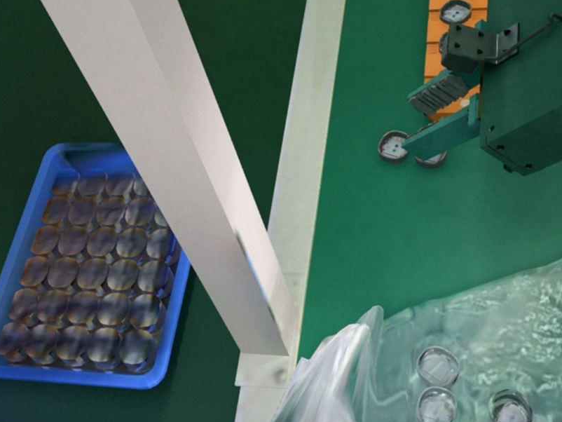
### What's the camera's distance to the grey round component seen at (455, 10)?
721 millimeters

### What's the camera's distance to the point at (485, 358)?
553 millimeters

### What's the camera's distance to the point at (38, 202)?
715 millimeters

### What's the camera's distance to the point at (9, 347)?
650 millimeters

### What's the camera's distance to the point at (45, 226)?
719 millimeters

### What's the camera's distance to the point at (267, 242)?
505 millimeters

### For this image, determine the depth of the point at (453, 43).
535 millimeters

